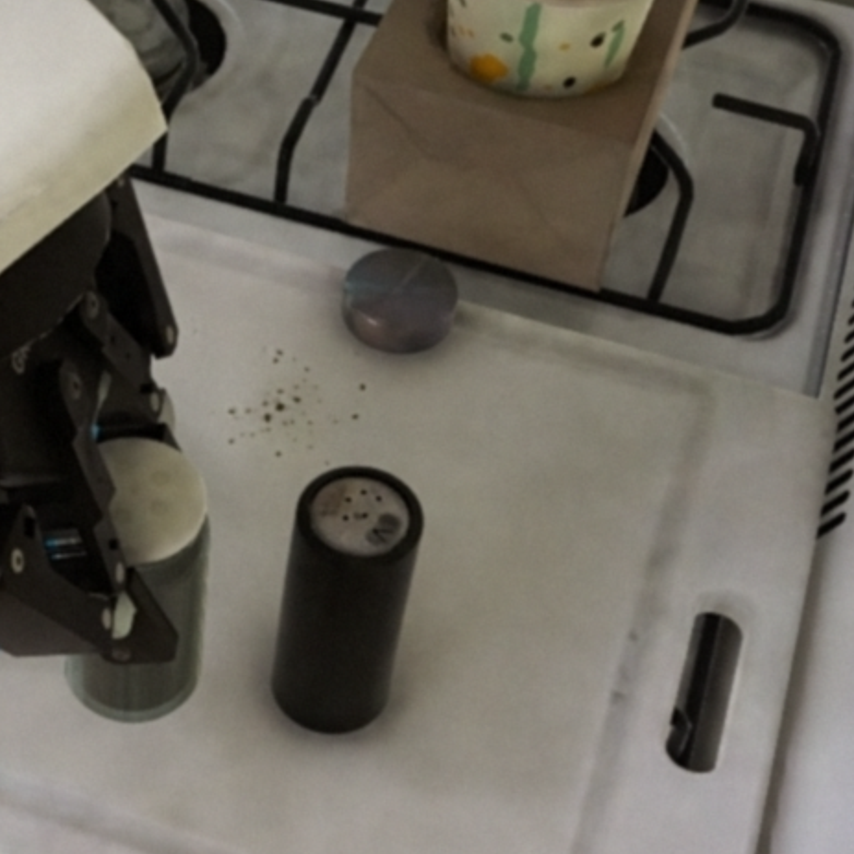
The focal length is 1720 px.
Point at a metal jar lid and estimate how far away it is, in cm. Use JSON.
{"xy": [401, 297], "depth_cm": 66.5}
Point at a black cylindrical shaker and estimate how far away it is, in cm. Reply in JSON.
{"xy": [325, 652], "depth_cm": 53.2}
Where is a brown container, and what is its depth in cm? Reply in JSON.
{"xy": [511, 196], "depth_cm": 68.7}
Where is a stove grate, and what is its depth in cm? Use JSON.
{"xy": [810, 161], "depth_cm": 79.5}
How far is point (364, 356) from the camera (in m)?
0.666
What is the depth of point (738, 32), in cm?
87.6
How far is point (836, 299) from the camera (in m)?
0.758
